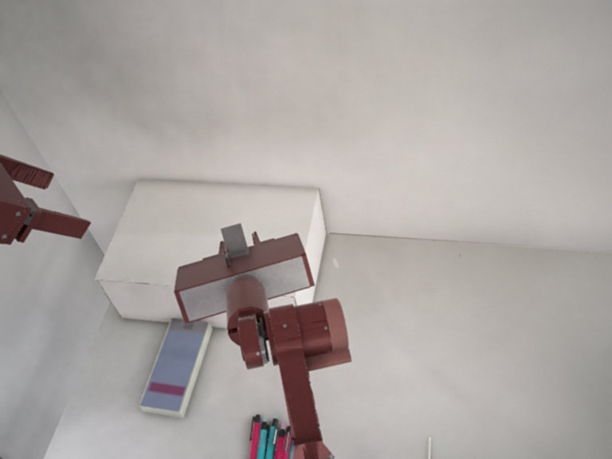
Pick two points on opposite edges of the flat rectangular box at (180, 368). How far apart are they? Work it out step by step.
Physical size ≈ 7.3 cm
Edge pixels: (155, 360), (197, 374)
Apparent size = sqrt((197 - 155)^2 + (374 - 360)^2) = 44 px
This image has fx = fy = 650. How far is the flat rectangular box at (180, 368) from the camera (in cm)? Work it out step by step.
Depth = focal length * physical size / apparent size = 650 * 7.3 / 44 = 107.8 cm
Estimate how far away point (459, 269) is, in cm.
111.0
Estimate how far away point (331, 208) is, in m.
1.134
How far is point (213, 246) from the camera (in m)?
1.049
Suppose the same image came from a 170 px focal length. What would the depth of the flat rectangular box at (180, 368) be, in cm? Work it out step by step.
Depth = focal length * physical size / apparent size = 170 * 7.3 / 44 = 28.2 cm
